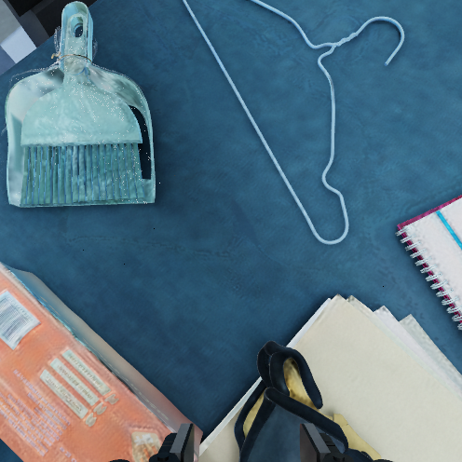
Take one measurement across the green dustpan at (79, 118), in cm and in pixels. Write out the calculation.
Real size ≈ 20.9 cm
Endpoints: (77, 1), (81, 204)
Apparent size = √((81 − 77)² + (204 − 1)²) = 203 px
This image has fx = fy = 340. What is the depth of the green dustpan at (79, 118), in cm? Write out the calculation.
Depth = focal length × real size ÷ apparent size = 340 × 20.9 ÷ 203 = 35.0 cm
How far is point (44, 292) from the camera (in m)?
0.314
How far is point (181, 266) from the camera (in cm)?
33.4
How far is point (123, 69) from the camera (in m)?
0.379
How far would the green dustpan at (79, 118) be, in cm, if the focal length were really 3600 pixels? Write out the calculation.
Depth = focal length × real size ÷ apparent size = 3600 × 20.9 ÷ 203 = 370.6 cm
